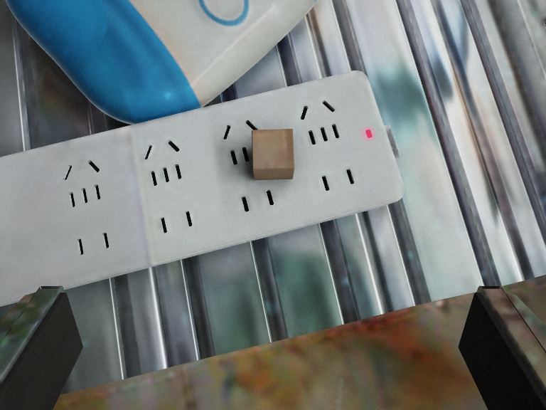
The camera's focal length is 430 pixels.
the small wooden cube at [269, 161] z-depth (inches): 8
the spot at pixel [93, 382] distance from viewpoint (inches): 9
the spot at pixel [434, 11] observed depth (inches): 11
sensor-to-spot at pixel [182, 327] distance (inches): 9
the spot at pixel [419, 45] / the spot at pixel [322, 79] distance (inches): 3
viewer distance to the spot at pixel [206, 258] (inches): 9
viewer distance to the spot at pixel [322, 79] (inches): 9
